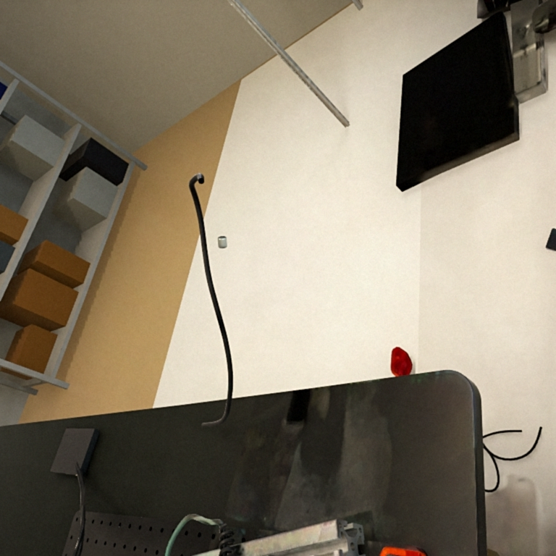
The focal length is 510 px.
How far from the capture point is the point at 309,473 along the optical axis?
21.65 inches

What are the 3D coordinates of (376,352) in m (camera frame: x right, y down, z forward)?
(0.294, 0.225, 1.537)

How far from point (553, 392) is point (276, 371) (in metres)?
0.892

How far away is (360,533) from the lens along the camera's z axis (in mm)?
462

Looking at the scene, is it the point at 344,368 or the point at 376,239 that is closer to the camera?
the point at 344,368

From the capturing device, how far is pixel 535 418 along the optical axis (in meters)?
1.156

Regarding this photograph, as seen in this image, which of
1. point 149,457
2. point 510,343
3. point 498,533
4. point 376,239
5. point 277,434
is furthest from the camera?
point 376,239

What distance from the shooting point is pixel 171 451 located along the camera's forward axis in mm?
731

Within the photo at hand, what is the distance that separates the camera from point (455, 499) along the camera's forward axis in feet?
1.429

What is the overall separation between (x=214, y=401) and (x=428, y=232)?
1107mm

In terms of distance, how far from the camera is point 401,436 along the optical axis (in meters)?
0.496

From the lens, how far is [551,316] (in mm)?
1236

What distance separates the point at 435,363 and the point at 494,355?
0.518 feet

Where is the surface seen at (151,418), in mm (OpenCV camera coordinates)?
(-198, 219, 802)

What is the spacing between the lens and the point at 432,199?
5.472 ft

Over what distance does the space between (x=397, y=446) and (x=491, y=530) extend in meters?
0.806

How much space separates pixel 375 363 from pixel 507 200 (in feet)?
1.985

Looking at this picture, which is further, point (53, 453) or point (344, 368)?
point (344, 368)

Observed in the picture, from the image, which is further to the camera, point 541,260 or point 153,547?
point 541,260

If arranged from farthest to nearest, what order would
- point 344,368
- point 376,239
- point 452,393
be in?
point 376,239
point 344,368
point 452,393

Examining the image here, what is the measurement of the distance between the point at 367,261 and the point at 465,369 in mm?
538

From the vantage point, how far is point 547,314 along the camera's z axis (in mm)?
1244

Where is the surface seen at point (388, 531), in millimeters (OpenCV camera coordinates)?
(100, 228, 463)
